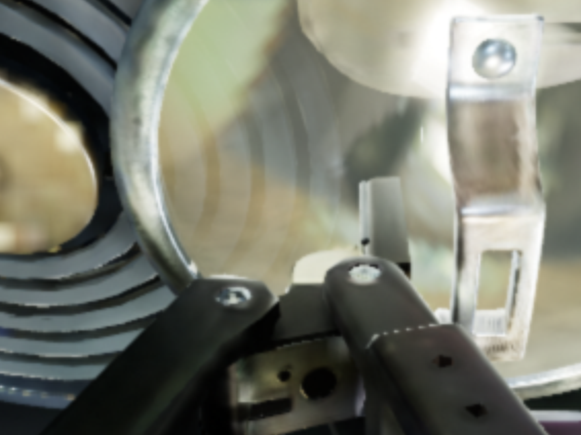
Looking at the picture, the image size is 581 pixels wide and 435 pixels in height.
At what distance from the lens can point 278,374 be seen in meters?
0.120

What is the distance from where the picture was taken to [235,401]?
120mm

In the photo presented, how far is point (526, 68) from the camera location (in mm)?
169

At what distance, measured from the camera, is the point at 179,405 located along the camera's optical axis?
0.099 metres

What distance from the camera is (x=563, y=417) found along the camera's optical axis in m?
0.096

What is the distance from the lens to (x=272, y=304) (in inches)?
4.61

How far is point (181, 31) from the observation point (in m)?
0.183

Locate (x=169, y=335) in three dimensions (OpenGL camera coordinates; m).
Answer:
(-0.015, -0.015, -0.109)

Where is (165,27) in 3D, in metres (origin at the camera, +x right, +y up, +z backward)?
(-0.026, 0.040, -0.183)

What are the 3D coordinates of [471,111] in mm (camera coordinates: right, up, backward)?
(37, 22, -171)

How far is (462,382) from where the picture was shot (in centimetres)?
9.0

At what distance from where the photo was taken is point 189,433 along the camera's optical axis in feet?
0.336
